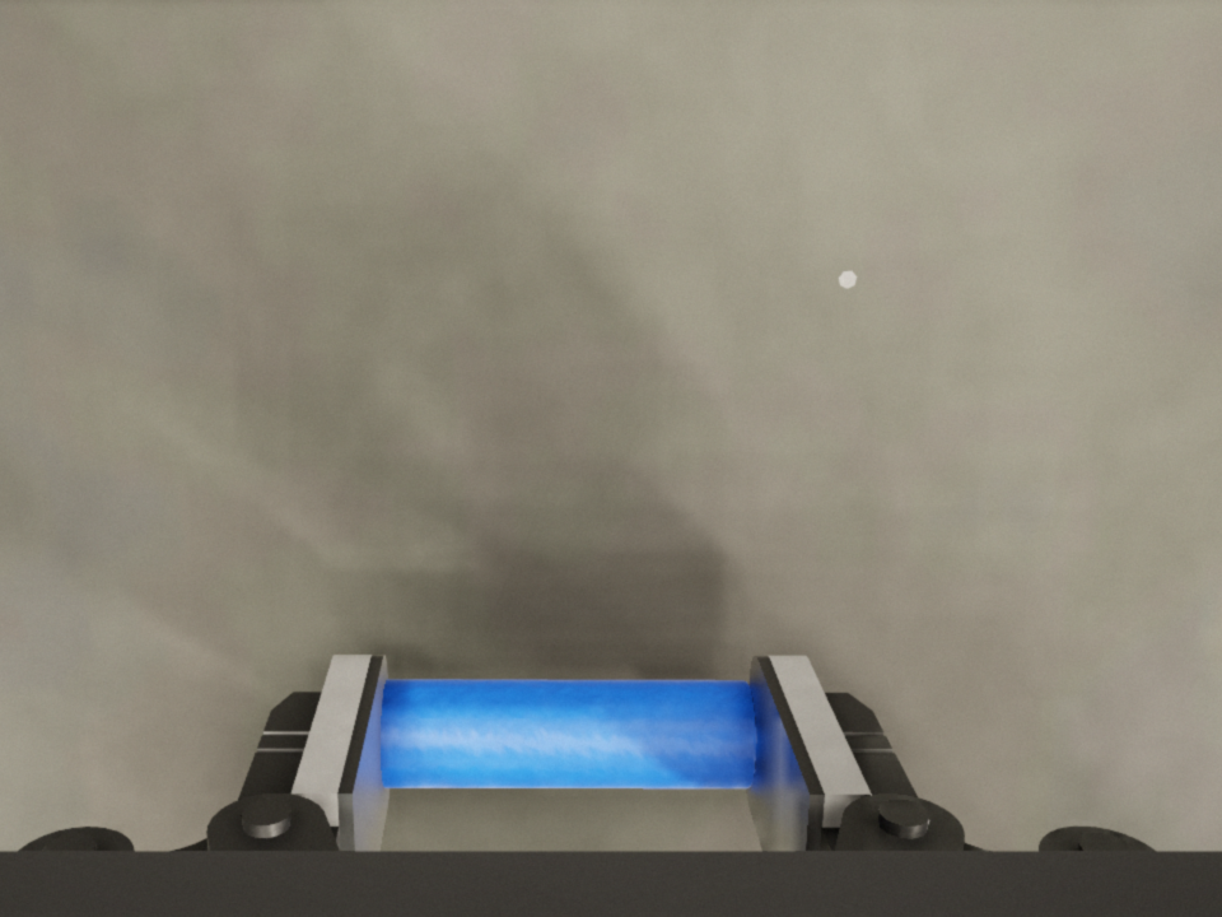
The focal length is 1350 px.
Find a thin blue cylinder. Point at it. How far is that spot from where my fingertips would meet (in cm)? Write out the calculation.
Where the fingertips would meet: at (569, 733), depth: about 17.9 cm
Thin blue cylinder: at (660, 729), depth: about 17.3 cm
Forward = object depth - fingertip depth = 17.3 - 17.9 = -0.6 cm
Right of the fingertips: about 1.1 cm
Down from the fingertips: about -0.2 cm
Straight-line distance = sqrt(forward^2 + right^2 + down^2) = sqrt((-0.6)^2 + 1.1^2 + (-0.2)^2) = 1.3 cm
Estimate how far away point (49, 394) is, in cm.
18.4
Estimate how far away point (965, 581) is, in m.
0.19
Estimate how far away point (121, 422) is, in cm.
18.5
